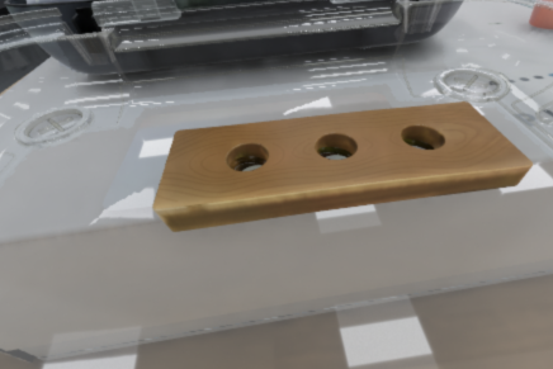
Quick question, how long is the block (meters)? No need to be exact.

0.11 m

